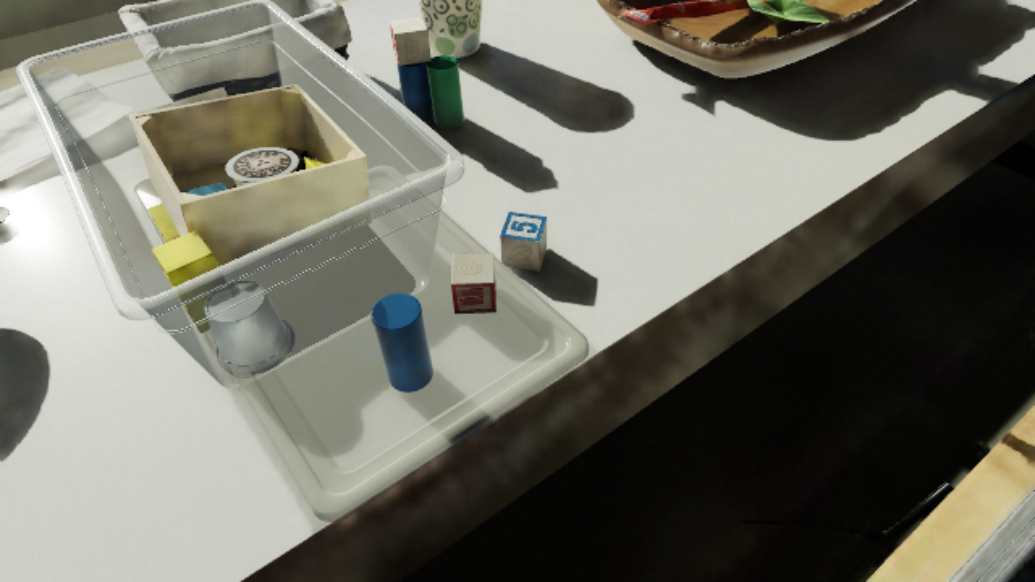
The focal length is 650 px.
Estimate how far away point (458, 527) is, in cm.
45.4
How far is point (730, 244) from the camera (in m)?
0.51
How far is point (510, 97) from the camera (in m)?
0.67
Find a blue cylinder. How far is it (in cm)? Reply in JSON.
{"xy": [401, 314], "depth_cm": 37.7}
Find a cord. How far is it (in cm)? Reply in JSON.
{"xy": [946, 490], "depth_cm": 39.2}
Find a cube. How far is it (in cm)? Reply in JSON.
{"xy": [403, 33], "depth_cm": 57.8}
